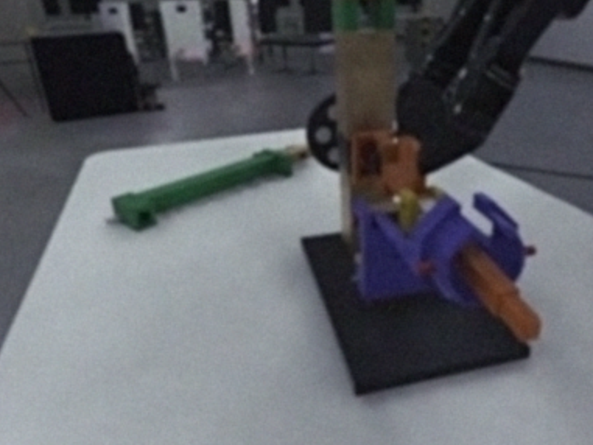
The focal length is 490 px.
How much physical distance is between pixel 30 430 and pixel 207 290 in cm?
17.0

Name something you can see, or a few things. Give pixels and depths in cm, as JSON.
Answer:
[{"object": "orange lever", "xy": [473, 268], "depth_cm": 25.2}, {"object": "long green beam", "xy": [170, 195], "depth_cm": 63.4}]

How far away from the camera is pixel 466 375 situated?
334 millimetres

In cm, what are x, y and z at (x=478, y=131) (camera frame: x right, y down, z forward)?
(11.0, -5.5, 28.2)

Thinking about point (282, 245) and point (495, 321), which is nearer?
point (495, 321)

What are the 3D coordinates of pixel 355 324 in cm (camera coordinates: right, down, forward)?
(4.6, 7.8, 37.8)

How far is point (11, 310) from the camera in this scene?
6.415ft

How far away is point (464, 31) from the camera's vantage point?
1.035ft

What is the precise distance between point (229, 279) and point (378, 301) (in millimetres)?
155

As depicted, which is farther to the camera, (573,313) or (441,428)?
(573,313)

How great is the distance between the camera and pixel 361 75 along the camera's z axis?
41.1 centimetres

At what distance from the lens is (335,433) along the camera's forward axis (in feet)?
0.996

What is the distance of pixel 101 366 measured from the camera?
384mm

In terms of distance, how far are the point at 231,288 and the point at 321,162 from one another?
16.6cm

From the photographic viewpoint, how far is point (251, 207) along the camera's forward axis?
0.639 metres

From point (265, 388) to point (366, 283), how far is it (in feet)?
0.339

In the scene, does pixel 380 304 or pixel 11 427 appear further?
pixel 380 304

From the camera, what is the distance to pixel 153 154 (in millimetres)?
890
